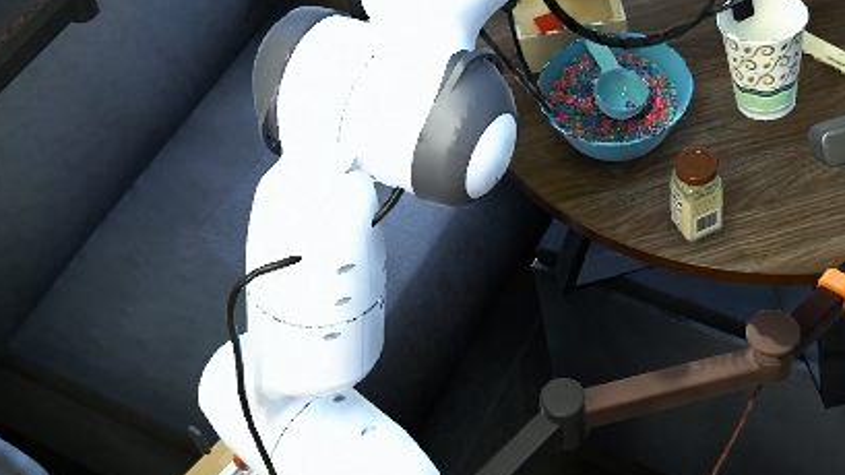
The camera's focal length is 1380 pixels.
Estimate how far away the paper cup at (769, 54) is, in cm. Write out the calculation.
Physical size ≈ 7.2 cm
Endpoints: (727, 54), (801, 54)
Size in the image = 801 − 727 = 74 px
Depth = focal length × physical size ÷ size in the image = 1380 × 7.2 ÷ 74 = 134.3 cm
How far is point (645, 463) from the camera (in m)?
2.370
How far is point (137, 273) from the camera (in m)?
2.363
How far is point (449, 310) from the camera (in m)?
2.483
